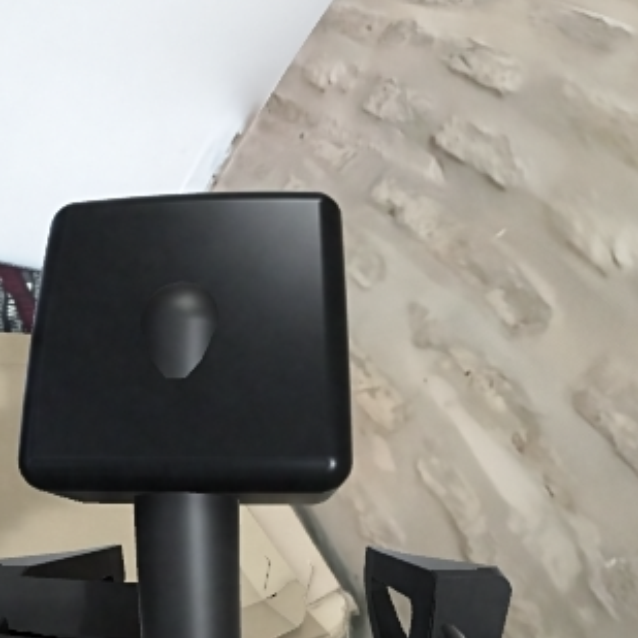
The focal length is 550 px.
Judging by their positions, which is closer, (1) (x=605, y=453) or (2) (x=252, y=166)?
(1) (x=605, y=453)

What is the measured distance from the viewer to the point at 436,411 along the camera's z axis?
51.0cm

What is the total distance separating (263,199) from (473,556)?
450 millimetres

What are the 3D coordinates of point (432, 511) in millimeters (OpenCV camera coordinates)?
(108, 174, 483)

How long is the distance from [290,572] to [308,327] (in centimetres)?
48.2

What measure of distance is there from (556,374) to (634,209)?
15.9cm

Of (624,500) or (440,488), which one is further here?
(440,488)

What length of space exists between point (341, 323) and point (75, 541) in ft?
1.344

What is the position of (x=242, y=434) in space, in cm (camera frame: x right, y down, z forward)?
(-0.9, 1.3, 6.0)

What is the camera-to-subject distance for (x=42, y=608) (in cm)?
9.5

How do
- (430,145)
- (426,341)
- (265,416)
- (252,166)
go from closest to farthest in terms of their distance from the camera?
(265,416)
(426,341)
(430,145)
(252,166)

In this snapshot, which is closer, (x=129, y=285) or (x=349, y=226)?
(x=129, y=285)

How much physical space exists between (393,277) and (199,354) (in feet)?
1.761

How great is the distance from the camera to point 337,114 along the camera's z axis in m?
0.727

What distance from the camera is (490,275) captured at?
1.651 ft

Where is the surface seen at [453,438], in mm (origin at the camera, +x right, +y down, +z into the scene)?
(124, 106, 489)

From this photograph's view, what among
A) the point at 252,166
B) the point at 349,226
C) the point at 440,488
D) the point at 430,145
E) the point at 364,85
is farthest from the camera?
the point at 252,166

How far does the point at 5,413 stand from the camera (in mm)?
451

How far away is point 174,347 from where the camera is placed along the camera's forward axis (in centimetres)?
6.3

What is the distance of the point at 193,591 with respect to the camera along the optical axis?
59 millimetres

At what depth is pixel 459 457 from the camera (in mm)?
479

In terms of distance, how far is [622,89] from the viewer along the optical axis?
438mm
